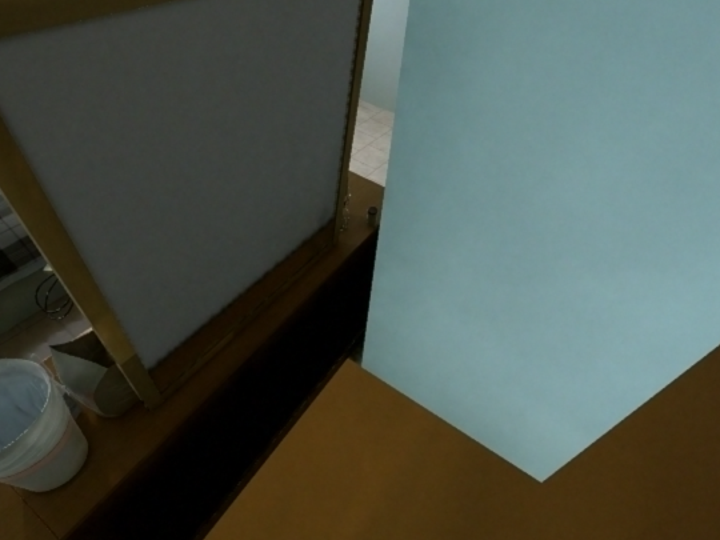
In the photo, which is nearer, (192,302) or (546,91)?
(546,91)

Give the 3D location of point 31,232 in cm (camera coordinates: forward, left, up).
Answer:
(65.6, 50.4, 5.9)

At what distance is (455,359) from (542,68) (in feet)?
4.021

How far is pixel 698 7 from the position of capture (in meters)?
0.694

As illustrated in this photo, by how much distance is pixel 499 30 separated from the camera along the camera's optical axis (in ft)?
2.964

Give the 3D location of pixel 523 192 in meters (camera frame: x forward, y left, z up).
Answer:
(1.117, -0.460, 0.218)

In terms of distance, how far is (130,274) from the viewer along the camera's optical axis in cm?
88.4

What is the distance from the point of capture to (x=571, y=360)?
139.8cm

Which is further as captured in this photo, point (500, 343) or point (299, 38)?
point (500, 343)

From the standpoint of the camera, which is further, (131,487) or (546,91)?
(131,487)

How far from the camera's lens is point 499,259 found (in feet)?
4.299

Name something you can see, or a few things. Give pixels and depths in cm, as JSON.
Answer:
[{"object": "white bin", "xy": [74, 458], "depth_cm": 109.7}, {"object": "framed rectangular panel", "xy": [190, 140], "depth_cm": 81.6}]

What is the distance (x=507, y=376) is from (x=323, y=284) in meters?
0.831

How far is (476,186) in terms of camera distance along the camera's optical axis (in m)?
1.192

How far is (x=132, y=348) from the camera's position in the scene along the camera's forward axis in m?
1.017

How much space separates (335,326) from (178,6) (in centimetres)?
155.2

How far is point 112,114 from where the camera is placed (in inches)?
26.00

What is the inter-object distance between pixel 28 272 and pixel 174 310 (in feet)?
5.523
